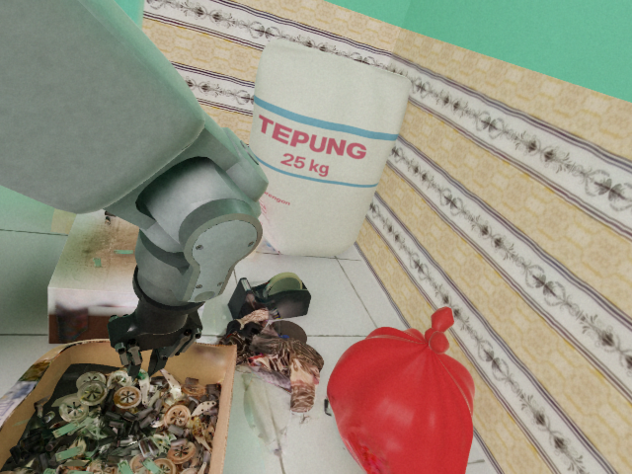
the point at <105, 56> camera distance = 7.0 inches
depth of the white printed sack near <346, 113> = 39.4 inches
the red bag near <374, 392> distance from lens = 24.7 inches
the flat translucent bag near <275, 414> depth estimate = 27.2 inches
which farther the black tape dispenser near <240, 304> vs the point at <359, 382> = the black tape dispenser near <240, 304>
